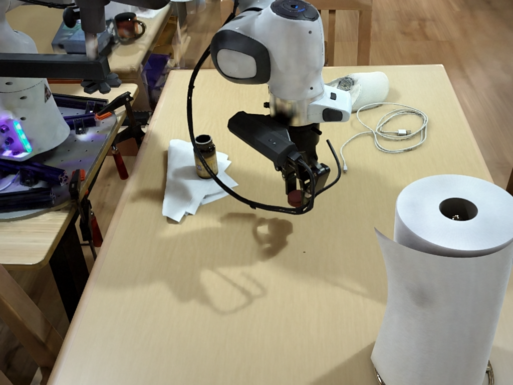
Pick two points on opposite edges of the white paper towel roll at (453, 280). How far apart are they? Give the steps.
Physical size ≈ 13.4 cm
Edges: (387, 278), (507, 282)
Size in the image = √((507 − 387)² + (282 − 278)²) = 120 px
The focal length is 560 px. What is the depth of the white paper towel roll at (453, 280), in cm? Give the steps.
Depth = focal length × physical size ÷ size in the image = 560 × 13.4 ÷ 120 = 62.5 cm
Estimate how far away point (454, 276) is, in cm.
59.9
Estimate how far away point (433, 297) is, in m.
0.632
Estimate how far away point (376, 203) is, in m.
1.092
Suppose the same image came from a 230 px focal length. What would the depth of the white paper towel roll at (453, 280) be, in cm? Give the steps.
Depth = focal length × physical size ÷ size in the image = 230 × 13.4 ÷ 120 = 25.7 cm
